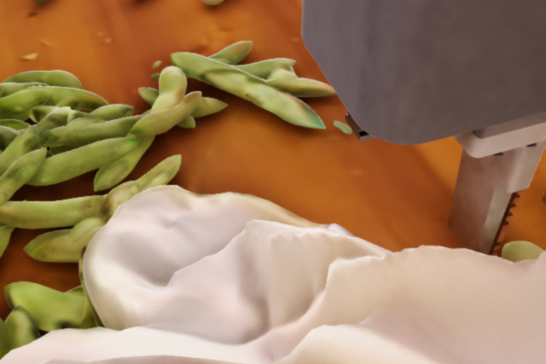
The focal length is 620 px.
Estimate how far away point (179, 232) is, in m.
0.201
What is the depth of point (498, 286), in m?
0.096
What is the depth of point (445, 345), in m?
0.094
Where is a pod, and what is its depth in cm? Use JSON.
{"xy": [52, 78], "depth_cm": 27.1}
